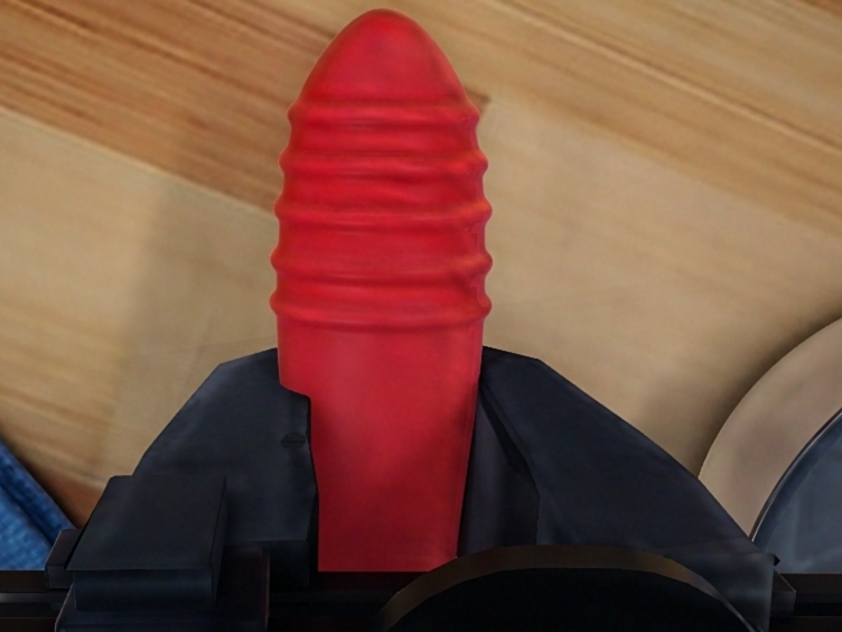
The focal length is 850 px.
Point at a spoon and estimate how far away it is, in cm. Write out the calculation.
Position in the image: (392, 431)
Opposite edges: (274, 289), (484, 289)
Apparent size = 484 - 274 = 210 px
True size ≈ 2.3 cm
Distance = focal length * true size / apparent size = 850 * 2.3 / 210 = 9.3 cm
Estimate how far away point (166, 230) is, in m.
0.14
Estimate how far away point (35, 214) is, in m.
0.14
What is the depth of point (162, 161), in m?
0.14
